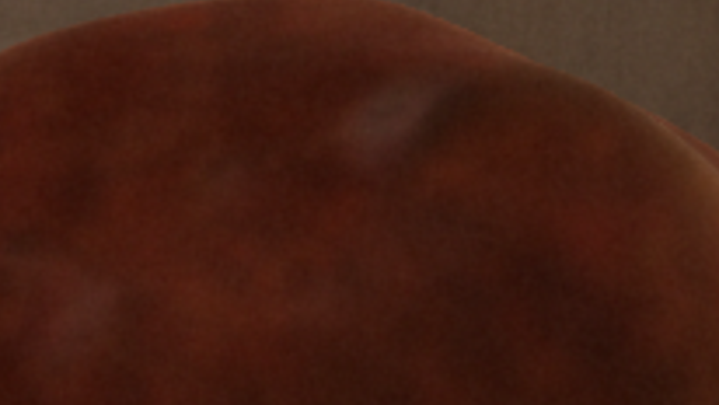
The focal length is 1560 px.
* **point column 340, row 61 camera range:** 84 mm
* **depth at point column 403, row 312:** 71 mm
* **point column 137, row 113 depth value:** 80 mm
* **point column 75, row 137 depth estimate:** 79 mm
